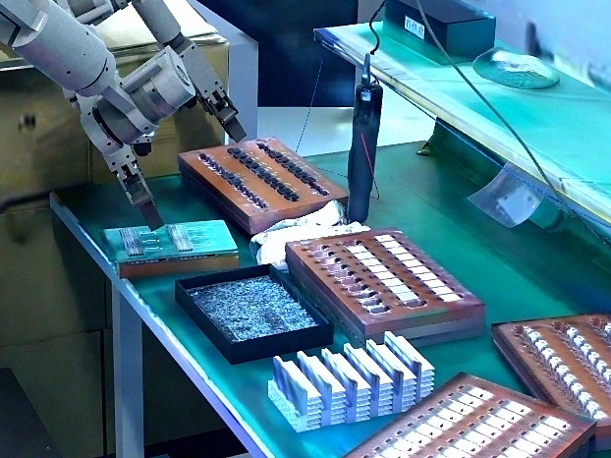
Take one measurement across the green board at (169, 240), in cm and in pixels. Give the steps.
True span ≈ 20.0 cm
Opposite edges: (103, 246), (230, 235)
Span in the image = sqrt((230 - 103)^2 + (246 - 235)^2) = 127 px
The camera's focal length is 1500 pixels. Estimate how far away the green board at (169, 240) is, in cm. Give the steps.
Distance from the camera = focal length * true span / span in the image = 1500 * 20.0 / 127 = 236.2 cm
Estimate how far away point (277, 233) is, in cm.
235.2
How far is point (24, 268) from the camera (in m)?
2.686
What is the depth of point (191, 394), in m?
2.927
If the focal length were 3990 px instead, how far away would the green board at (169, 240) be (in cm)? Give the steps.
Distance from the camera = focal length * true span / span in the image = 3990 * 20.0 / 127 = 628.3 cm
